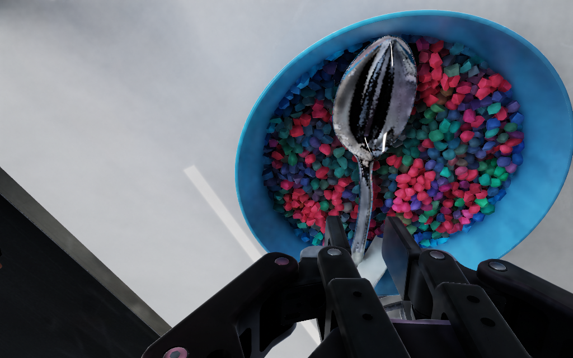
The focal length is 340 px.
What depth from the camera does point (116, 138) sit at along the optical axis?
0.833 feet

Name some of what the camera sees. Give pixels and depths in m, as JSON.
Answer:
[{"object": "spoon", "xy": [362, 92], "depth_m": 0.184}, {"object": "blue bowl", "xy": [512, 227], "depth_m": 0.202}]

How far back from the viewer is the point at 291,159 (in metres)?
0.203

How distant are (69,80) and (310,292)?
223mm

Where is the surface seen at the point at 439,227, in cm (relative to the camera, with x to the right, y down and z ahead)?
(10.2, 3.3, 22.5)

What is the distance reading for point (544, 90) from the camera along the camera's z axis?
160 mm

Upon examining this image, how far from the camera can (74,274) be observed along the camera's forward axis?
1627mm

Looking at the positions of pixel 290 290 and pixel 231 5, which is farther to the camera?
pixel 231 5

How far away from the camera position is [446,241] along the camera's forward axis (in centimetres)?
23.1

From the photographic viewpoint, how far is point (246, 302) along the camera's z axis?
9.5 centimetres

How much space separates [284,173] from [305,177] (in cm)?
1.4

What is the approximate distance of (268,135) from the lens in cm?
19.8

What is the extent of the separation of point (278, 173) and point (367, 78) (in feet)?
0.248

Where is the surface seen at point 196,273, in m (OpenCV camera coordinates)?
(-0.086, 0.091, 0.326)

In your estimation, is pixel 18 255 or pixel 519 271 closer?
pixel 519 271

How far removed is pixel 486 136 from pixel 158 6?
0.675 feet

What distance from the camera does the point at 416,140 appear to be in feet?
0.656

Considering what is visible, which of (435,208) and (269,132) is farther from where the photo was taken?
(435,208)
